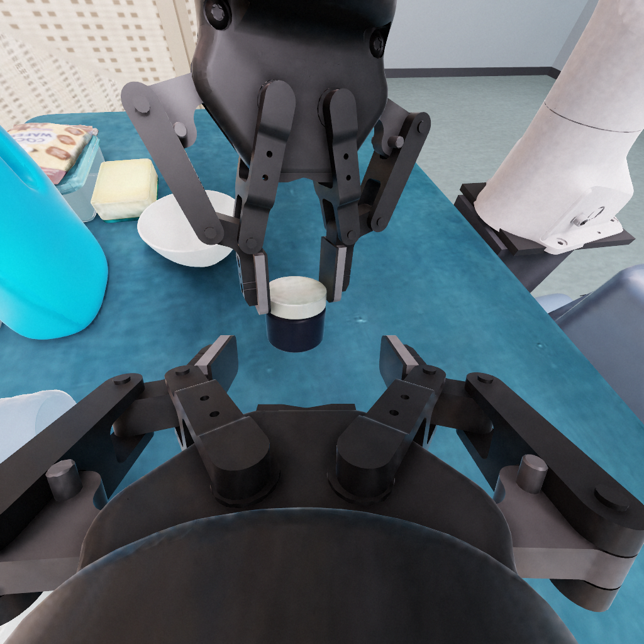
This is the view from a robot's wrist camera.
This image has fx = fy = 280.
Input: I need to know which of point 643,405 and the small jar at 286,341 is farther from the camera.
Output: point 643,405
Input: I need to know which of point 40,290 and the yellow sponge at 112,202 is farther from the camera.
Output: the yellow sponge at 112,202
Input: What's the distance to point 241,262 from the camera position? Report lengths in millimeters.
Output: 146 mm
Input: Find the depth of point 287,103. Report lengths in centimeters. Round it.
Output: 11 cm
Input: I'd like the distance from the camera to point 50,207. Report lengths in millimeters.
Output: 258 mm
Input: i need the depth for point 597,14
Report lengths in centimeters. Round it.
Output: 28 cm
